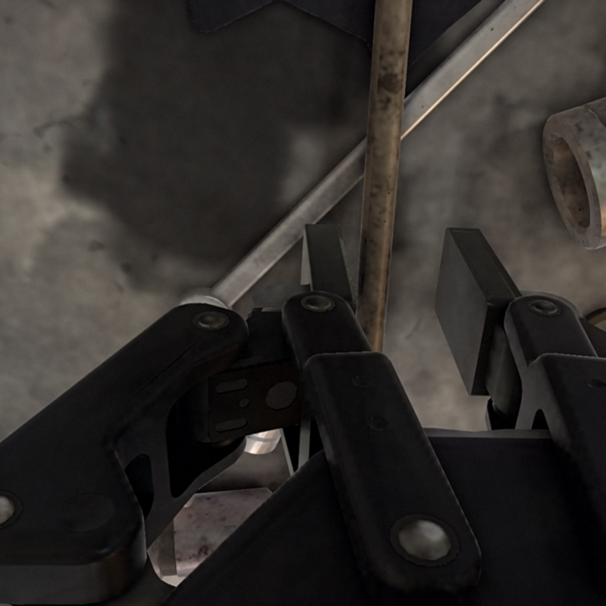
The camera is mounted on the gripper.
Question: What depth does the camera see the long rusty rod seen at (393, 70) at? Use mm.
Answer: roughly 150 millimeters

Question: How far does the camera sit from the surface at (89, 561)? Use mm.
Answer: roughly 77 millimeters

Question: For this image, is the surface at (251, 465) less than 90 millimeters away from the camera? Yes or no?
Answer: no

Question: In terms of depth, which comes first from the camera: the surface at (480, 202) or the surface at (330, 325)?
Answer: the surface at (330, 325)

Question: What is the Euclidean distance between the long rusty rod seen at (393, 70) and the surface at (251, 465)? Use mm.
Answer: roughly 120 millimeters

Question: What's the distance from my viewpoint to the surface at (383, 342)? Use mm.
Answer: roughly 176 millimeters

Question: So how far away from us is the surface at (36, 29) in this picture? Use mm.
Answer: roughly 155 millimeters

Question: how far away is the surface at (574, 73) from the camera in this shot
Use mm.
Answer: roughly 166 millimeters

